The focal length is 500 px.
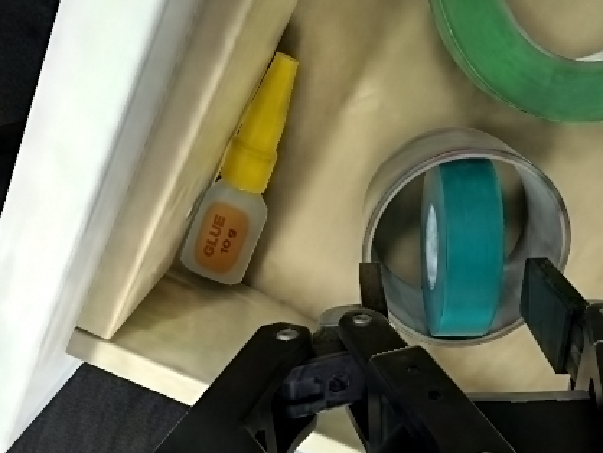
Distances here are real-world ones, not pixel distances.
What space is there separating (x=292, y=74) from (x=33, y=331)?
12.8 cm

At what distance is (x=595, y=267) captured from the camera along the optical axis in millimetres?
232

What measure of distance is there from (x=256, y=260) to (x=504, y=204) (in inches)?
4.79

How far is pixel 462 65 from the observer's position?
20.1cm

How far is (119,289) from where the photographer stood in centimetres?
17.0

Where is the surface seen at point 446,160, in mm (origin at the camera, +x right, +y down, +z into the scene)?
(52, -22, 177)

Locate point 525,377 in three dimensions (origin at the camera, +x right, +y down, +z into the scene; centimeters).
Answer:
(12.5, 8.4, 25.6)

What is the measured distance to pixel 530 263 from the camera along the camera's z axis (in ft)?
0.502

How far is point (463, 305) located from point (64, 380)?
0.155m

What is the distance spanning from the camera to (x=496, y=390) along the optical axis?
0.855ft

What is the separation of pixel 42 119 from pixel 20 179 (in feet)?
0.056

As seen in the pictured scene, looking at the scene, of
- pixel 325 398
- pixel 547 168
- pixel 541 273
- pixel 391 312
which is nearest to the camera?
pixel 325 398

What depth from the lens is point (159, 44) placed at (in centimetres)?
12.9

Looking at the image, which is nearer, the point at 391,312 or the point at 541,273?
the point at 541,273

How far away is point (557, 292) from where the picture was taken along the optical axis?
0.432 ft

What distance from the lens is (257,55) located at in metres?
0.185

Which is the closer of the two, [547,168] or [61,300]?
[61,300]
